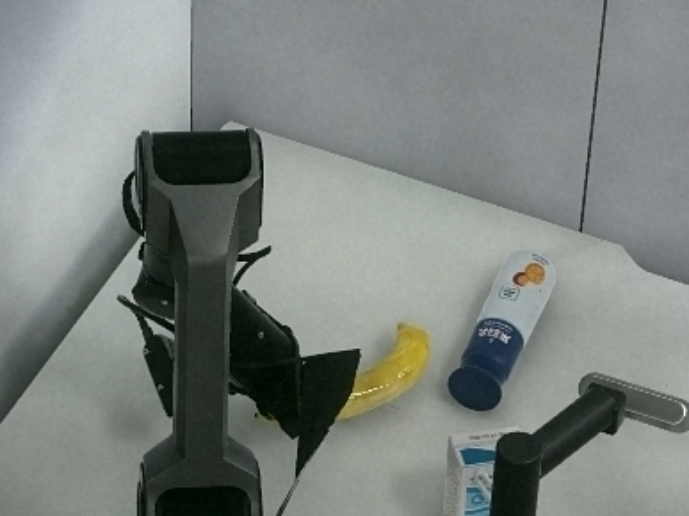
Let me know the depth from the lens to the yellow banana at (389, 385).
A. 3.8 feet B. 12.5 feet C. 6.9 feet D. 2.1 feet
B
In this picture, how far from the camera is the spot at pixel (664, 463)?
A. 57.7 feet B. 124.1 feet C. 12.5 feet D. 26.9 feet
C
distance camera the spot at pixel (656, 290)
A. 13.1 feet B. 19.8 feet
A
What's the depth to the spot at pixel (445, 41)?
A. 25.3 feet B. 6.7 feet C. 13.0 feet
C
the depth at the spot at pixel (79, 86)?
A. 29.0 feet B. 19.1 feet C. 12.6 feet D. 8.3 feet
C
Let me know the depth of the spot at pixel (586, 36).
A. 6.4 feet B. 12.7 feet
B
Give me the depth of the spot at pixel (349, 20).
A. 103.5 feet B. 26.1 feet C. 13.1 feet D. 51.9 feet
C
